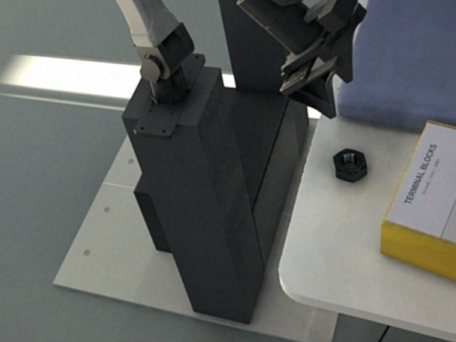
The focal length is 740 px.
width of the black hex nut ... 0.046 metres
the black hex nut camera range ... 1.081 metres
